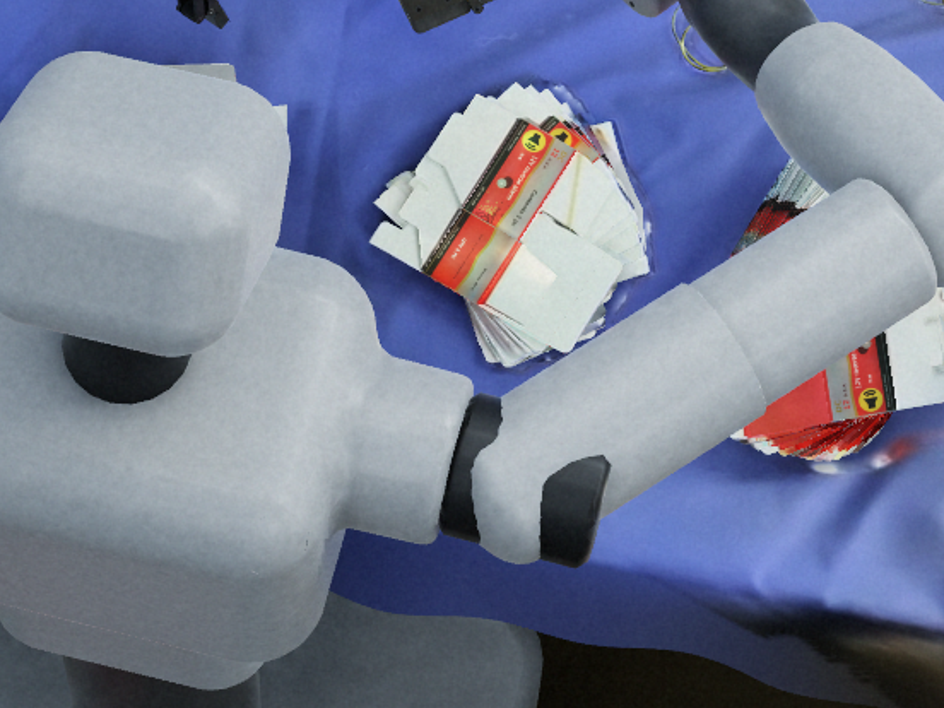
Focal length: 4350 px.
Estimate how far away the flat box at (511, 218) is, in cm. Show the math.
Real span ≈ 15.6 cm
Edge pixels: (419, 164), (615, 280)
Span in the image = √((615 − 419)² + (280 − 164)²) = 228 px
Distance from the camera = focal length × real span ÷ span in the image = 4350 × 15.6 ÷ 228 = 297.6 cm
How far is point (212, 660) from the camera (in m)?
2.665
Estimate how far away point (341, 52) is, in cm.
303.0
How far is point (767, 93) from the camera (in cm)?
263.1
